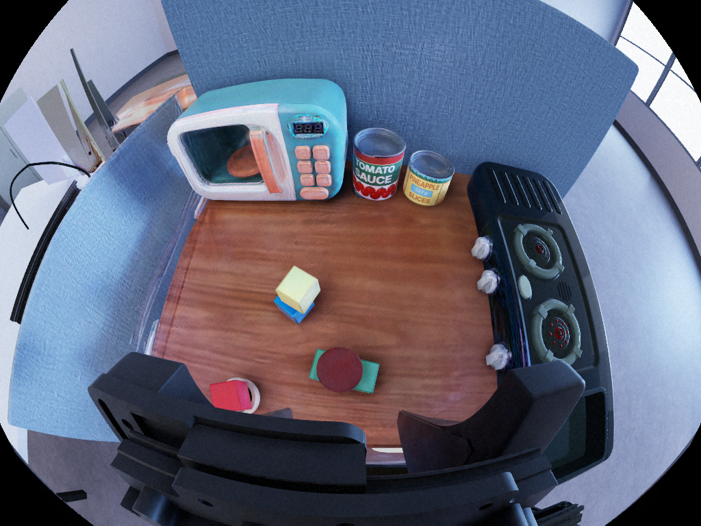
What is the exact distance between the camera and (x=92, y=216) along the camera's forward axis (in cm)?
27.2

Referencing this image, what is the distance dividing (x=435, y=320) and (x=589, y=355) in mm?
219

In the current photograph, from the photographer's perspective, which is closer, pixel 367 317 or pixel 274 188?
pixel 367 317

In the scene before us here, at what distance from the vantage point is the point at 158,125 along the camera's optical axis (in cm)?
36.0

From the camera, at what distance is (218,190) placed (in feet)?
1.13

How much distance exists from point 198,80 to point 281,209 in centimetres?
24.2

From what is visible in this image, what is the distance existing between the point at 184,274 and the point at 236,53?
1.003ft

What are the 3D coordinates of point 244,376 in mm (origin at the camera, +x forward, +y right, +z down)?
(254, -115, 123)

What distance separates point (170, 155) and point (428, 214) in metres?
0.49

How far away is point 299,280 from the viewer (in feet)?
0.81

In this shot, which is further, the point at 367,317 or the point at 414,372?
the point at 367,317

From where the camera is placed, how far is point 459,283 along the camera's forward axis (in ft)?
1.03

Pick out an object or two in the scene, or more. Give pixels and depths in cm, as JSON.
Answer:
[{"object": "dark red round block", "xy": [343, 368], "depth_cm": 22.1}, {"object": "pale yellow block", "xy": [296, 282], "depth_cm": 24.4}, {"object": "tomato sauce can", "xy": [370, 170], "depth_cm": 32.3}]

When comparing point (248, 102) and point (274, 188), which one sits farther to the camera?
point (274, 188)

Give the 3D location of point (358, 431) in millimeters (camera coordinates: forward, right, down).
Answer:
(37, 1, 27)

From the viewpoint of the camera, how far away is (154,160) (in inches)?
14.82

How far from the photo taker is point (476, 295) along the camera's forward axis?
30.5 centimetres

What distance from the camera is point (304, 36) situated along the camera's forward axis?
0.24 m
